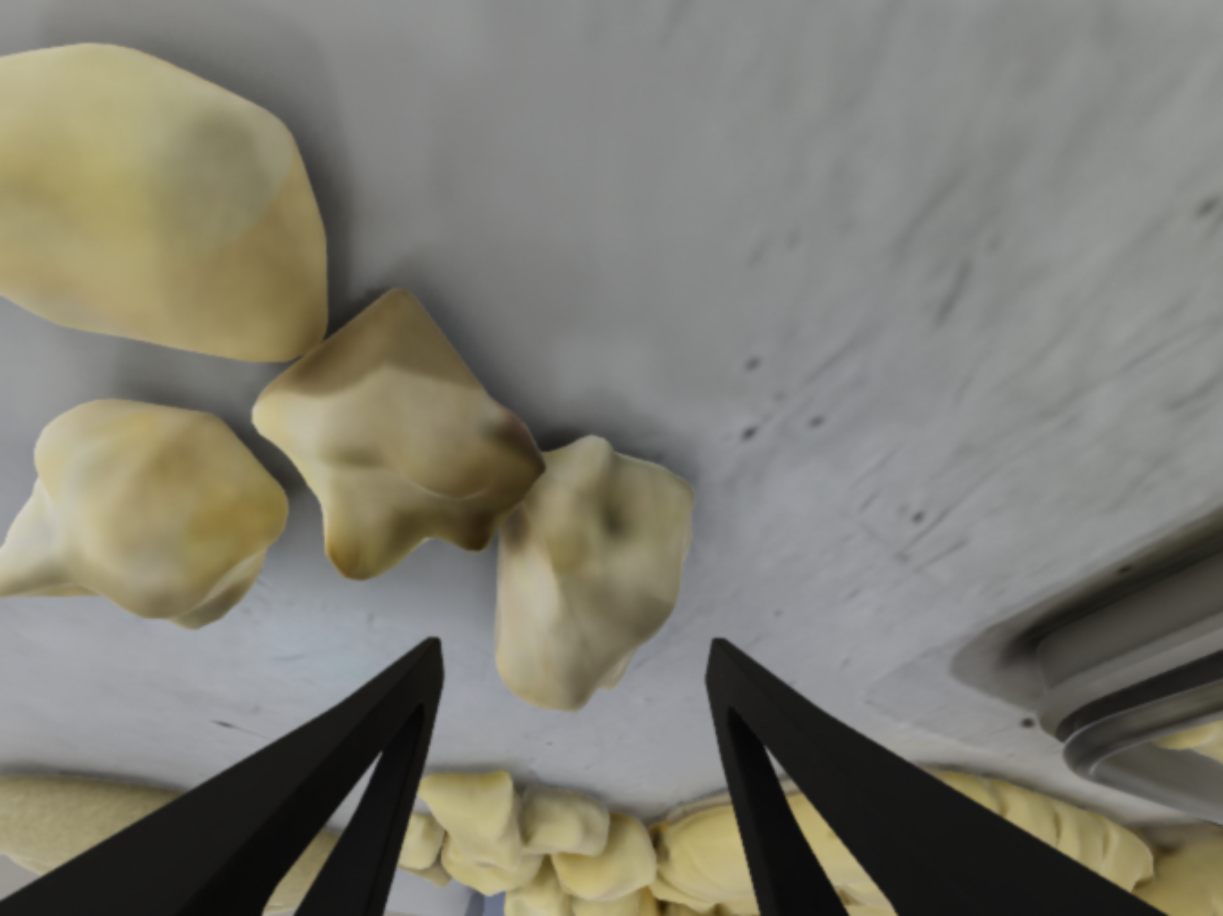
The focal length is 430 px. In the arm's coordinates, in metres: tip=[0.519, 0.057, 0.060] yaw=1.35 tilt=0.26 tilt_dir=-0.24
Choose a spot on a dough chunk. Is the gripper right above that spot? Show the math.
Dough chunk: pixel (463, 798)
Going straight down, the gripper lands at: (574, 645)
Error right in the image ≈ -0.061 m
Error up in the image ≈ -0.200 m
Image right, in the arm's axes = (cos(yaw), sin(yaw)) = (cos(1.35), sin(1.35)) = (0.219, 0.976)
Image up, in the arm's axes = (-sin(yaw), cos(yaw)) = (-0.976, 0.219)
Move = error right * image right + error up * image up = -0.061 * (0.219, 0.976) + (-0.200) * (-0.976, 0.219) = (0.182, -0.103) m
Target = tip + move = (0.519, 0.057) + (0.182, -0.103) = (0.701, -0.046) m
Length of the move = sqrt(0.182^2 + (-0.103)^2) = 0.209 m
Lined up (within 0.02 m)? 0.209 >= 0.02, so no
